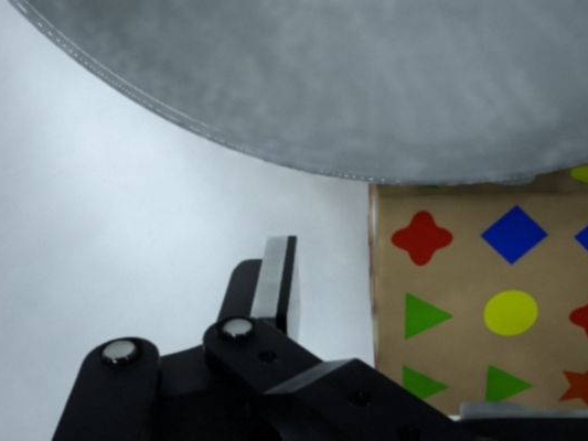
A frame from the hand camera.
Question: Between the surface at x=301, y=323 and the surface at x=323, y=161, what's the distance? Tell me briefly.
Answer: As the crow flies, the surface at x=301, y=323 to the surface at x=323, y=161 is 11.4cm.

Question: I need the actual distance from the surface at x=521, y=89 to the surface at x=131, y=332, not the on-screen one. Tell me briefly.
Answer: The actual distance between the surface at x=521, y=89 and the surface at x=131, y=332 is close to 14.3cm.

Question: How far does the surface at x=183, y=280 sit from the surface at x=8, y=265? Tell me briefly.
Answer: The estimated distance from the surface at x=183, y=280 to the surface at x=8, y=265 is 5.2cm.

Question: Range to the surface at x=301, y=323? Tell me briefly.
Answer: Seen from the camera, the surface at x=301, y=323 lies at a depth of 20.2cm.

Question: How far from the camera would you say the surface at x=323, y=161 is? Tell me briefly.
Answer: The range from the camera to the surface at x=323, y=161 is 9.5cm.

